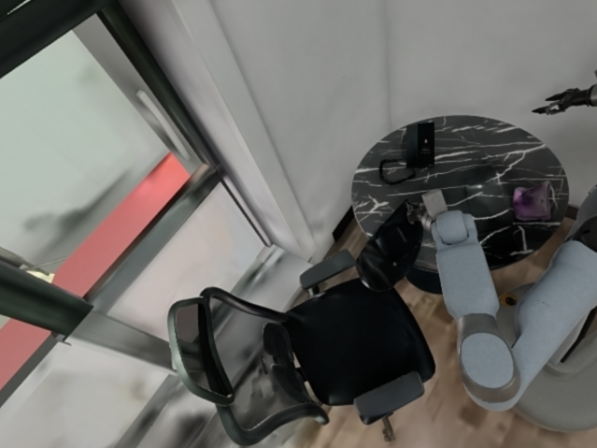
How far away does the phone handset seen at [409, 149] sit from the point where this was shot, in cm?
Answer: 150 centimetres
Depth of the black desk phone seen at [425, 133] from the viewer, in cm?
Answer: 149 centimetres
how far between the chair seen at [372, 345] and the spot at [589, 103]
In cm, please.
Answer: 113 centimetres
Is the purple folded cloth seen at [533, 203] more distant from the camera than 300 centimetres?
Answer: no
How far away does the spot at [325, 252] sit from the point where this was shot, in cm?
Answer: 220 centimetres
